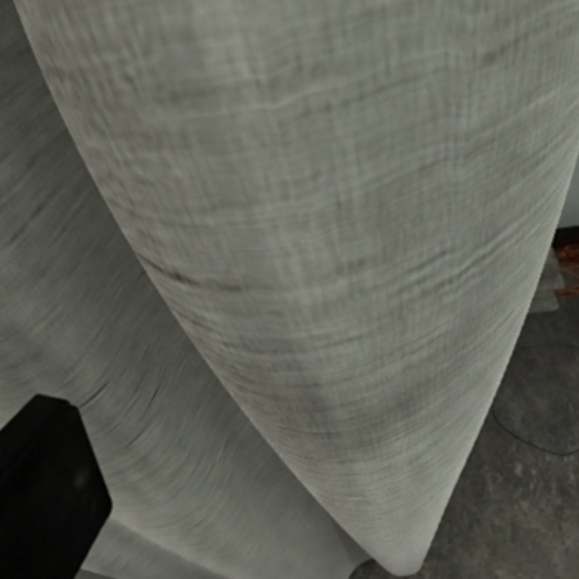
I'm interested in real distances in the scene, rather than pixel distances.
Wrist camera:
- point-to-point distance the spot at pixel (201, 380)–the spot at pixel (434, 468): 0.17 metres
- point-to-point distance the spot at pixel (309, 462)–the spot at pixel (233, 318): 0.07 metres
- point-to-point distance the spot at pixel (220, 334)–the spot at pixel (70, 455): 0.03 metres
- sensor-to-spot at pixel (201, 380) distance: 0.29 metres
- depth difference (the spot at pixel (21, 86) farther than the spot at pixel (220, 334)): 0.05 metres
